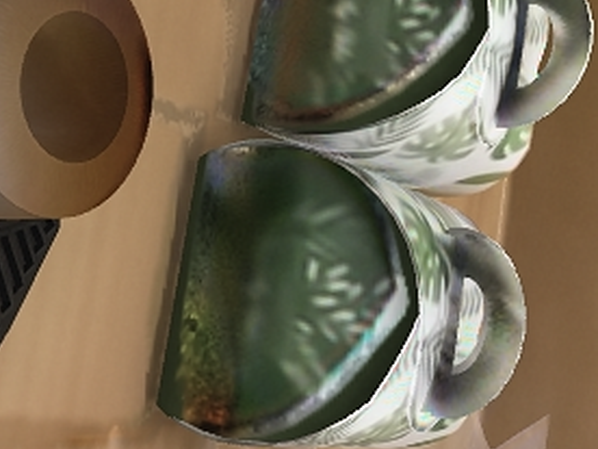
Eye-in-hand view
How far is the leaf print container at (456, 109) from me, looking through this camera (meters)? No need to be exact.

0.30 m

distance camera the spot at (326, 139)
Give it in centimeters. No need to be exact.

30 cm

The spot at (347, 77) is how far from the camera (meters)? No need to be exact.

0.30 m

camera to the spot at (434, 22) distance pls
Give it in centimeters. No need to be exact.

30 cm

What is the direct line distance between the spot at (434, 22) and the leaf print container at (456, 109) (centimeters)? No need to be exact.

2 cm

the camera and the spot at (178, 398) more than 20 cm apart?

yes

